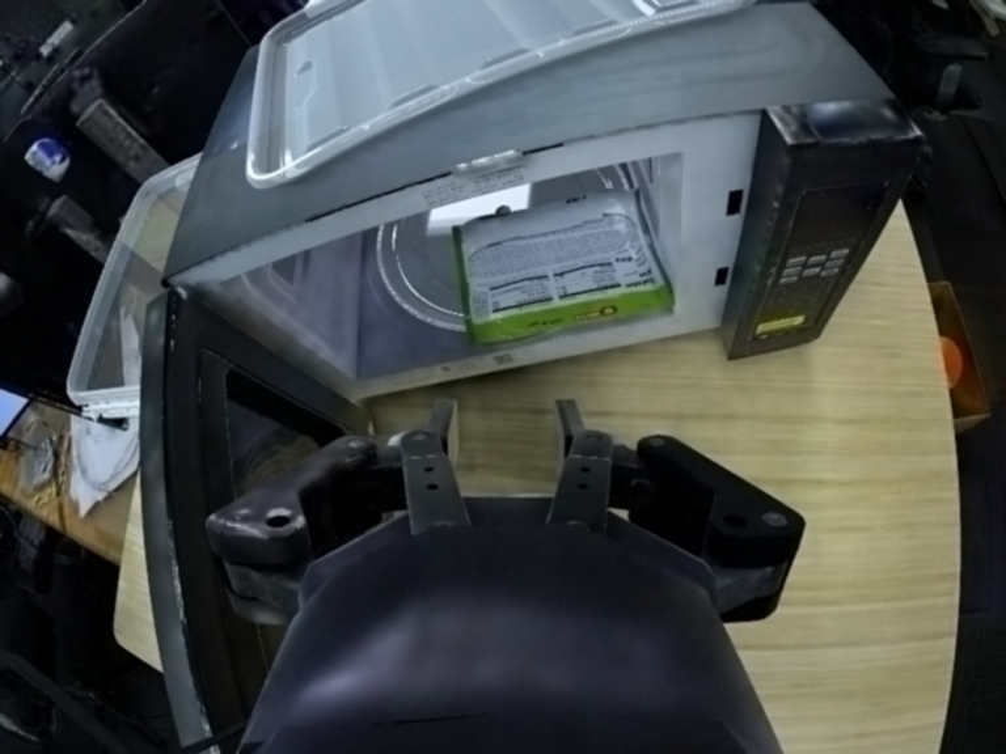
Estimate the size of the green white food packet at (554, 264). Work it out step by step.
Real size ≈ 15.5 cm
Edge pixels: (459, 285), (652, 244)
Apparent size = √((652 − 459)² + (285 − 244)²) = 197 px
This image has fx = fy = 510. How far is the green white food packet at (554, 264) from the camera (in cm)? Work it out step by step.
Distance from the camera = focal length × real size ÷ apparent size = 510 × 15.5 ÷ 197 = 40.1 cm
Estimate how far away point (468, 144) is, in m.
0.23
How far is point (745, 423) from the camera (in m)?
0.39
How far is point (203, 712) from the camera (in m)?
0.16
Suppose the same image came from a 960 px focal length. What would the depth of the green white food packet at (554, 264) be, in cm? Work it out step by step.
Distance from the camera = focal length × real size ÷ apparent size = 960 × 15.5 ÷ 197 = 75.5 cm
